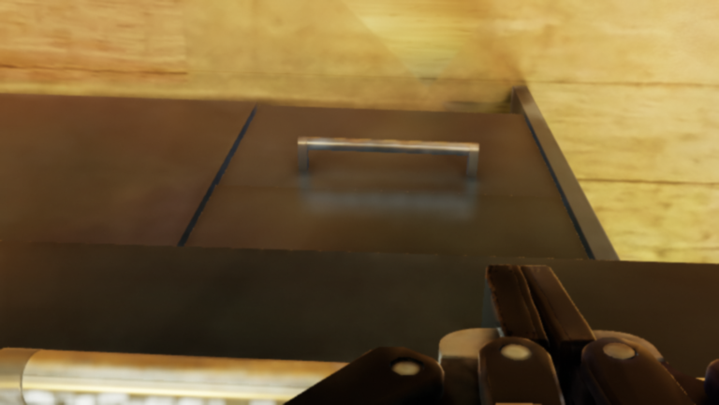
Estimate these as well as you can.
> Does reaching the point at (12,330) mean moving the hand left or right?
Left
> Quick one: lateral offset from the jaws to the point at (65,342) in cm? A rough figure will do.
Left 12 centimetres
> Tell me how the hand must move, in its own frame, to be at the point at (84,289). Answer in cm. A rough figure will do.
Left 13 centimetres; down 3 centimetres; forward 8 centimetres
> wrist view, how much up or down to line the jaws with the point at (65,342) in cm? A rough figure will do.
Down 4 centimetres
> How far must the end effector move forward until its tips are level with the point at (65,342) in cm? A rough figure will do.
5 centimetres
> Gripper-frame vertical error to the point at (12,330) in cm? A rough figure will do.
Down 4 centimetres
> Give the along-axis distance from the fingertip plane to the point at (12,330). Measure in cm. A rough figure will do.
5 centimetres
